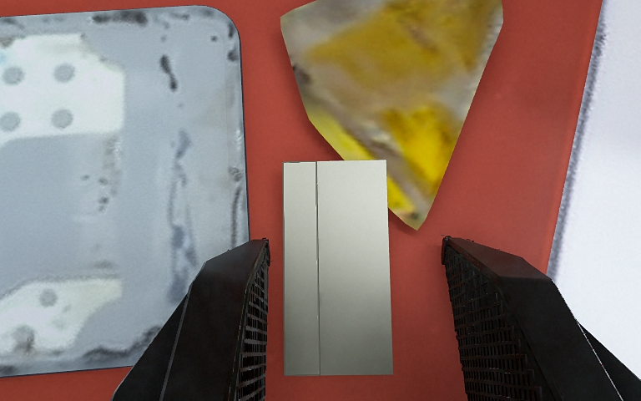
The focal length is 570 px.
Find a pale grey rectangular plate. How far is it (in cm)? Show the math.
Pixel: (340, 207)
Edges: (335, 160), (338, 374)
Apparent size = sqrt((338 - 335)^2 + (374 - 160)^2) = 214 px
Physical size: about 3.9 cm
Distance = focal length * physical size / apparent size = 570 * 3.9 / 214 = 10.4 cm
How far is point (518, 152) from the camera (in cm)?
11.5
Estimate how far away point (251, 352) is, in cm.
7.4
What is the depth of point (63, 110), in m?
0.116
